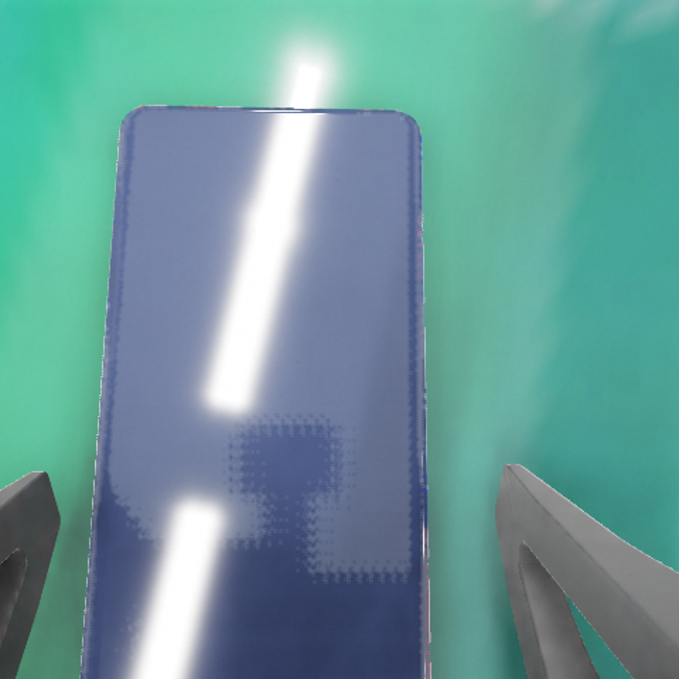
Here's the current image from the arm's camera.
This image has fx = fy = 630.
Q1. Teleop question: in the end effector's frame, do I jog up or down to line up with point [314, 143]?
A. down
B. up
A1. B

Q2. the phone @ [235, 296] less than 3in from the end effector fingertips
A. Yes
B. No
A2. A

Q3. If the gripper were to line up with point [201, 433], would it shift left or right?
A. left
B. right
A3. A

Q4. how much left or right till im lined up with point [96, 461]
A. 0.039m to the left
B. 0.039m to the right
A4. A

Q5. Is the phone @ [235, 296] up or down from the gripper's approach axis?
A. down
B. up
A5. B

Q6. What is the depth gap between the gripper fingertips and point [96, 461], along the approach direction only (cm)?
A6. 1.2cm

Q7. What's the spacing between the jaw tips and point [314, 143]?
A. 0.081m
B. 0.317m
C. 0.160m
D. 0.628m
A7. A

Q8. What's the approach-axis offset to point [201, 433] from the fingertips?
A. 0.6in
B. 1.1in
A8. A

